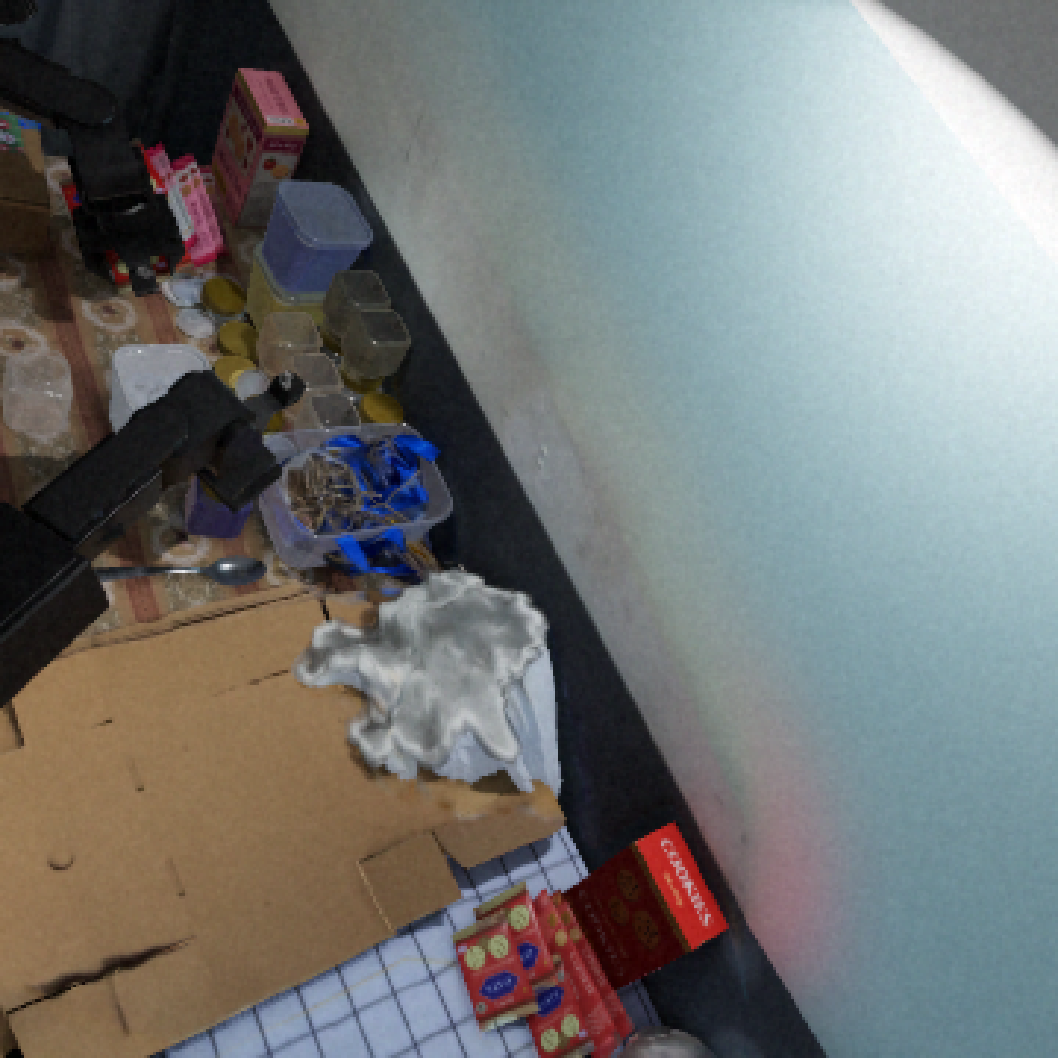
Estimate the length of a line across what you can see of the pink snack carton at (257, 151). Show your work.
Physical span ≈ 22.2 cm
Edges: (235, 229), (280, 73)
Span in the image = √((280 − 235)² + (229 − 73)²) = 162 px
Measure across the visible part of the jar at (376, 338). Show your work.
Physical span ≈ 9.4 cm
Edges: (358, 375), (392, 309)
Span in the image = √((392 − 358)² + (375 − 309)²) = 74 px
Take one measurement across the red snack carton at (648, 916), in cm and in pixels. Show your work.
Physical span ≈ 11.8 cm
Edges: (616, 855), (672, 960)
Span in the image = √((672 − 616)² + (960 − 855)²) = 119 px
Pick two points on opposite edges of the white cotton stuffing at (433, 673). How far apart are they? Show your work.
Physical span ≈ 29.2 cm
Edges: (297, 655), (555, 689)
Span in the image = √((555 − 297)² + (689 − 655)²) = 260 px
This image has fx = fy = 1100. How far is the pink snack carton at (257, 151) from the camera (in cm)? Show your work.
Depth = focal length × physical span / span in the image = 1100 × 22.2 / 162 = 150.7 cm
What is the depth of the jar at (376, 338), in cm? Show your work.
Depth = focal length × physical span / span in the image = 1100 × 9.4 / 74 = 139.7 cm
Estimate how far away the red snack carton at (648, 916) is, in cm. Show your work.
Depth = focal length × physical span / span in the image = 1100 × 11.8 / 119 = 109.1 cm
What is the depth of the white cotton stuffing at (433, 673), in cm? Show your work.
Depth = focal length × physical span / span in the image = 1100 × 29.2 / 260 = 123.5 cm
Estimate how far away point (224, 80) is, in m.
1.66
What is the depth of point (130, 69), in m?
1.68
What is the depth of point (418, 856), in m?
1.16
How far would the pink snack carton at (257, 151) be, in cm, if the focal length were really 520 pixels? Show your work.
Depth = focal length × physical span / span in the image = 520 × 22.2 / 162 = 71.3 cm
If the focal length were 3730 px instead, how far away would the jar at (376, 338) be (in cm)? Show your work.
Depth = focal length × physical span / span in the image = 3730 × 9.4 / 74 = 473.8 cm
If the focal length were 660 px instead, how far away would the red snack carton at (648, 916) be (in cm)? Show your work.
Depth = focal length × physical span / span in the image = 660 × 11.8 / 119 = 65.4 cm
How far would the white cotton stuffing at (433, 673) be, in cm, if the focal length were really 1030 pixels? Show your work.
Depth = focal length × physical span / span in the image = 1030 × 29.2 / 260 = 115.7 cm
